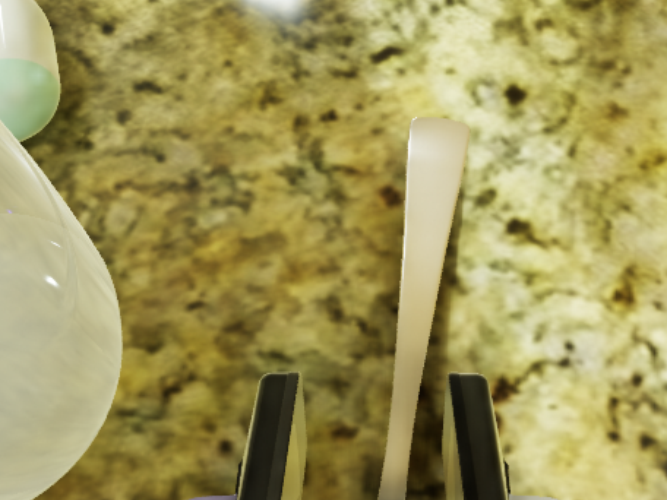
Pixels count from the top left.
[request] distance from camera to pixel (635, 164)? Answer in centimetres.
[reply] 17.0 cm.
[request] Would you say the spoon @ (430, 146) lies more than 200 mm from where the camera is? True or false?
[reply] False.
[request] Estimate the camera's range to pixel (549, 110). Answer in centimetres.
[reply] 17.7 cm.
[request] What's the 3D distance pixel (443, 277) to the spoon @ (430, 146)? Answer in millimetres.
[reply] 34 mm.
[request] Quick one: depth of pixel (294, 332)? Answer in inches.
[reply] 6.3 in.
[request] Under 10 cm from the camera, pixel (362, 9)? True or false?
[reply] False.
